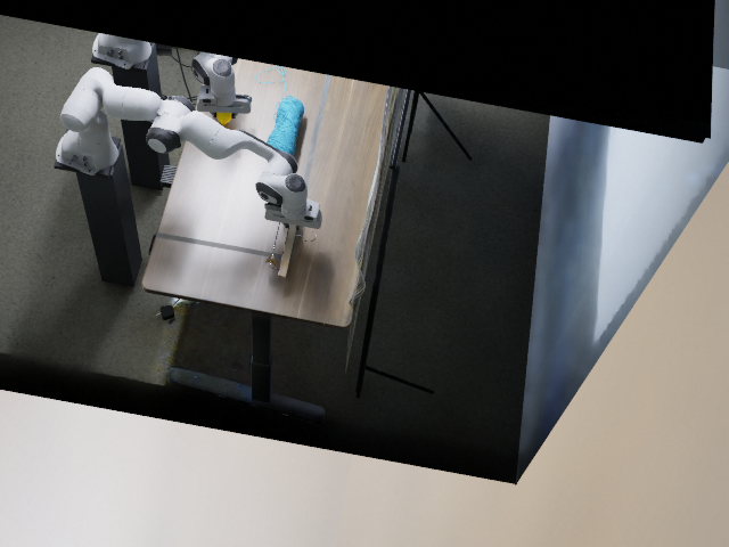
direct distance the wooden clip hanger at (289, 243)–the teal yarn at (283, 133): 1.5 feet
pixel (360, 71)–pixel (478, 125) distance: 10.0 feet
depth at the wooden clip hanger at (289, 243): 14.1 feet
real distance pixel (244, 417) to pixel (51, 192): 4.5 feet
direct distance pixel (532, 136)–pixel (555, 381): 5.4 feet
